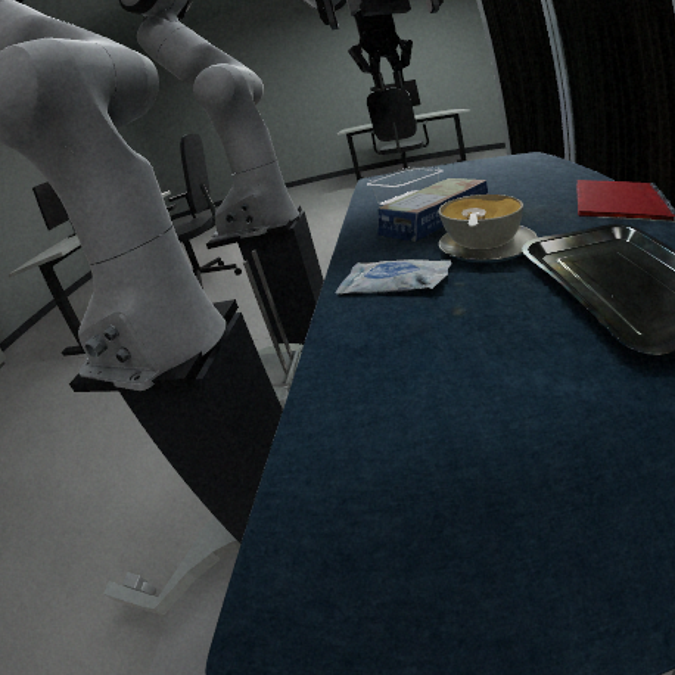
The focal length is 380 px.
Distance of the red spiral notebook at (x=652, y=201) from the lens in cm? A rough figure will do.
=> 46cm
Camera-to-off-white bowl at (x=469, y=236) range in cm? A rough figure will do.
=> 44cm
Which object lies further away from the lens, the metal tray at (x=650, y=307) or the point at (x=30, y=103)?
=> the metal tray at (x=650, y=307)
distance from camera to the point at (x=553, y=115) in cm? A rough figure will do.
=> 89cm
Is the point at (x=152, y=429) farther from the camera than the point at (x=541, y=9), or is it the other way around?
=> the point at (x=541, y=9)
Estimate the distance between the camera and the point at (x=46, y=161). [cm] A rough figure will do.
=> 25cm
